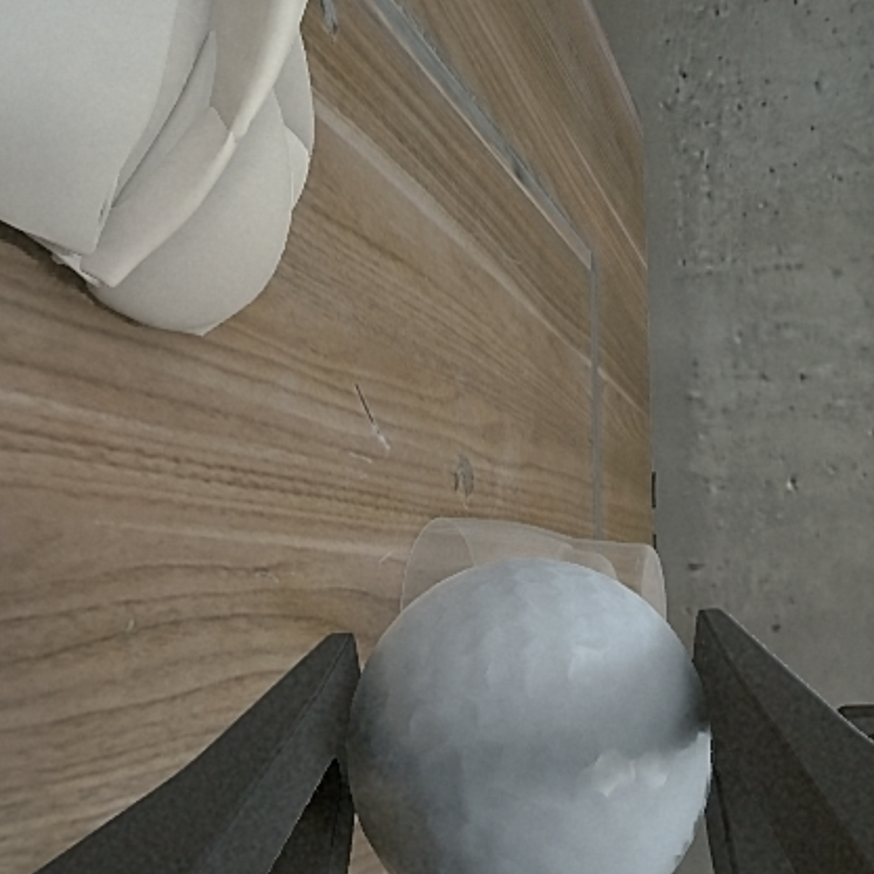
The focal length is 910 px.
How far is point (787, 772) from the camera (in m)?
0.07
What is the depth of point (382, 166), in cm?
41.9
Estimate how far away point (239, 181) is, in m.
0.23
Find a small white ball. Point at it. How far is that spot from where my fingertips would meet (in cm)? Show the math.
Where the fingertips would meet: pixel (524, 659), depth ≈ 11.3 cm
Small white ball: pixel (531, 833), depth ≈ 8.6 cm
Ahead = object depth - fingertip depth = 8.6 - 11.3 = -2.7 cm
Right of the fingertips ≈ 0.1 cm
Down from the fingertips ≈ 1.1 cm
Total distance = √(ahead² + right² + down²) = √((-2.7)² + 0.1² + 1.1²) = 2.9 cm
